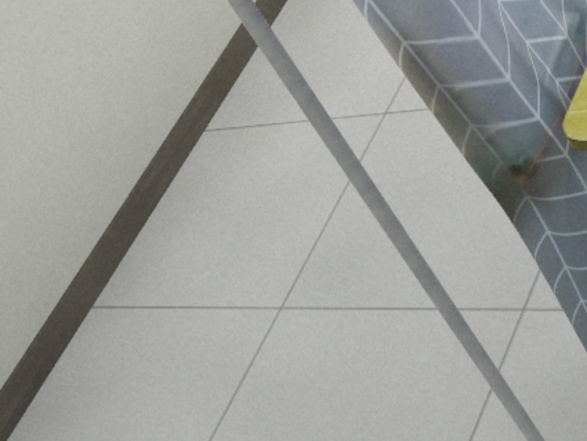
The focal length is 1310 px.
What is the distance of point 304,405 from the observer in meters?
2.564

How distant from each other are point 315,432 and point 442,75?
1.162 metres

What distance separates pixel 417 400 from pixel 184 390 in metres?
0.597

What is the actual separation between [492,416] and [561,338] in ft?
0.641

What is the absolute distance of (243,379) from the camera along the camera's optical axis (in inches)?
106.96

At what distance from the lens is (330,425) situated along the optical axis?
248.8cm

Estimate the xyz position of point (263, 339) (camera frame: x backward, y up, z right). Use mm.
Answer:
(-2776, -251, -64)

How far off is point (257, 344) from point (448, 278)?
1.457ft

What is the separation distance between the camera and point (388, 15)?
145.2 centimetres

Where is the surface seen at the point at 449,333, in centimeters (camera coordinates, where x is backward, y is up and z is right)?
(-249.3, -21.8, 29.9)

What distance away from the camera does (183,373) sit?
2.835 metres

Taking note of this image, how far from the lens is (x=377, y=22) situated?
4.774ft

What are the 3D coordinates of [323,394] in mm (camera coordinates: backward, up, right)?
(-2558, -341, 59)

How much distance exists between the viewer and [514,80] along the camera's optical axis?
1539 mm

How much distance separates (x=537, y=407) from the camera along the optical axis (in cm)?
224.8

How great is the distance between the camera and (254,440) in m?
2.569
